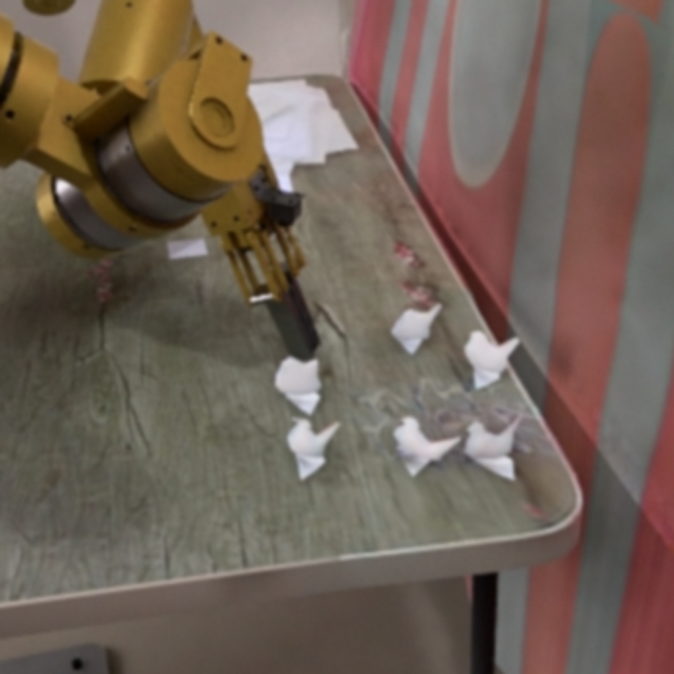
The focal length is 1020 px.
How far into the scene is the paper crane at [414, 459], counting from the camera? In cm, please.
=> 84.4
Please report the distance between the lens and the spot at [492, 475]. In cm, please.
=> 82.6
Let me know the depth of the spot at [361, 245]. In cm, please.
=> 120.1
